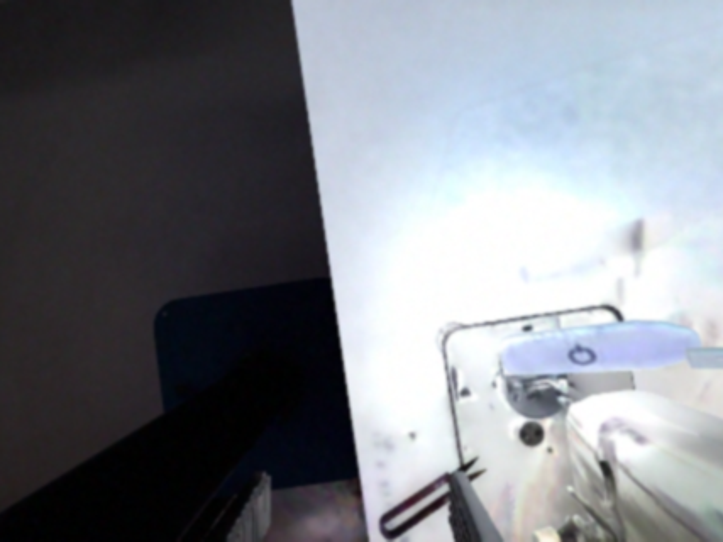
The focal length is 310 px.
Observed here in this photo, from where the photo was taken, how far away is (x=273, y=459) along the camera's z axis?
2.662ft

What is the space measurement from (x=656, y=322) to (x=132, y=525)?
1.544 feet

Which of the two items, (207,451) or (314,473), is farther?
(314,473)

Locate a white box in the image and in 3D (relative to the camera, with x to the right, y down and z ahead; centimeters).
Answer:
(627,354), at (12.2, 3.9, 13.5)

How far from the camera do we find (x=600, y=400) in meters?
0.20

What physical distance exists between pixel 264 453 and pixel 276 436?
53mm

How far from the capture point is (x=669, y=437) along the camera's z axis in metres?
0.15

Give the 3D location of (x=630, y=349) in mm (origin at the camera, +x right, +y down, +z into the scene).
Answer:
(123, 37, 134)

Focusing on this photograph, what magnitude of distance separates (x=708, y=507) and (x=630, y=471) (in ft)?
0.12

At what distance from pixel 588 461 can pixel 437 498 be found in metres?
0.17

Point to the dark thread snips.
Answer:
(402, 529)

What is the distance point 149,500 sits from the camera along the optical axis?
0.35 m

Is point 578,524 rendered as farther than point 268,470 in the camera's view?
No

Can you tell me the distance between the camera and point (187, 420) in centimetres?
47.4

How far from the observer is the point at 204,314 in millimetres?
838

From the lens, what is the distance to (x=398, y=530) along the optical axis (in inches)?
11.56

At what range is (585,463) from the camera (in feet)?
0.63

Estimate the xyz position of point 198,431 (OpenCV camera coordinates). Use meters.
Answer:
(-0.239, 0.240, 0.466)

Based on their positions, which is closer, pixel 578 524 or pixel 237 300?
pixel 578 524
